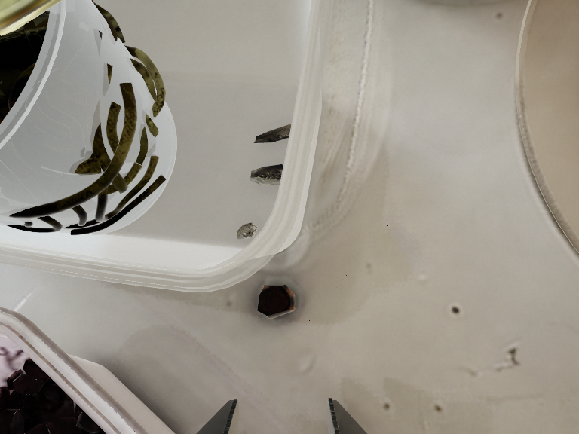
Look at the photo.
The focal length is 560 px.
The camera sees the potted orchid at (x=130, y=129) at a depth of 20.2 centimeters.
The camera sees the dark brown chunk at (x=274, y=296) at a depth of 23.8 centimeters.
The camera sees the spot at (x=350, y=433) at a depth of 12.6 centimeters.
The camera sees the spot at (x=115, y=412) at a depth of 17.9 centimeters.
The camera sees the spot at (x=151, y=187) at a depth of 23.7 centimeters.
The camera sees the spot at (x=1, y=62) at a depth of 19.6 centimeters.
